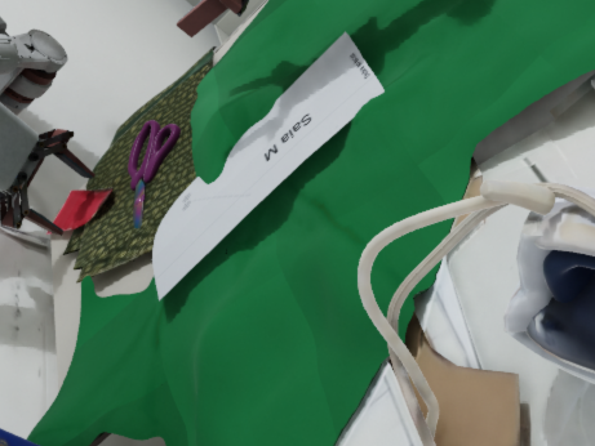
Q1. Camera-to-purple handled scissors at (155, 156) range?
A1. The purple handled scissors at (155, 156) sit about 100.6 cm away.

Q2. In terms of distance from the camera, does point (573, 32) exceed point (199, 183)?
A2. no

Q3. nearer the camera? point (289, 262) or point (147, 187)
A3. Point (289, 262) is closer to the camera.

Q4. Quick one: depth of point (124, 231)?
A4. Looks like 96.8 cm.

Q5. how far apart the purple handled scissors at (155, 156) and point (368, 123)
A5. It comes to 37.8 cm.

Q6. Let me know the depth of point (593, 369).
A6. The camera is 44.1 cm from point (593, 369).

Q7. From this vantage point, how far off is point (368, 123)?
A7. Around 71.6 cm.

